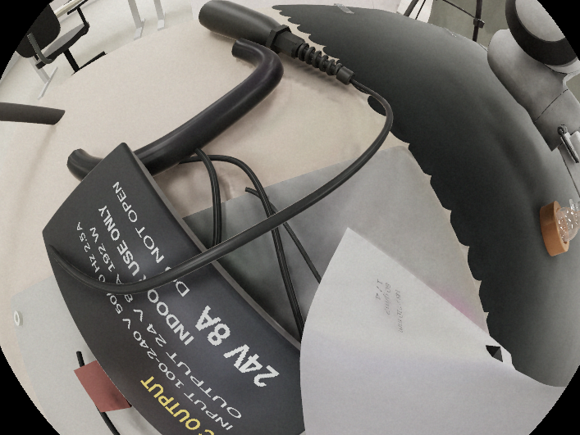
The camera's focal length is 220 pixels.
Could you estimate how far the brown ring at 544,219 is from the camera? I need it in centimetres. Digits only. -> 16.6
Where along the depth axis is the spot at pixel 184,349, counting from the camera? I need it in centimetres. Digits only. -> 7.1
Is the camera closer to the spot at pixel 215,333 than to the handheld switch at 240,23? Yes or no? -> yes
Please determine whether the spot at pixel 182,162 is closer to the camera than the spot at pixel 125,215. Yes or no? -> no
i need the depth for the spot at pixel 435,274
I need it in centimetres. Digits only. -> 12.5
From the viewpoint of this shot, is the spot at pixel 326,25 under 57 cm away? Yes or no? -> yes
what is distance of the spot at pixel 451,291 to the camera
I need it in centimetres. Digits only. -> 12.3
